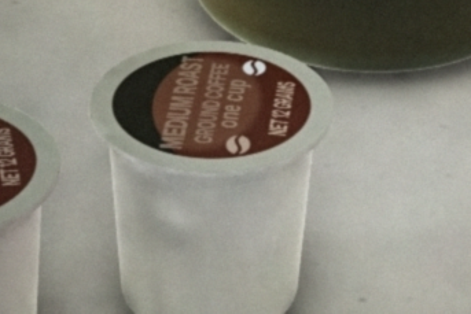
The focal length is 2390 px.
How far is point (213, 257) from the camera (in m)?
0.476
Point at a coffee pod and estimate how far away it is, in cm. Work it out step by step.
Location: (247, 150)
Edges: (112, 177), (308, 177)
Size in pixels = 308 - 112 = 196 px
True size ≈ 3.9 cm
Depth = focal length · true size / size in pixels = 2390 · 3.9 / 196 = 47.6 cm
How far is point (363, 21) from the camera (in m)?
0.569
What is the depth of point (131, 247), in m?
0.485
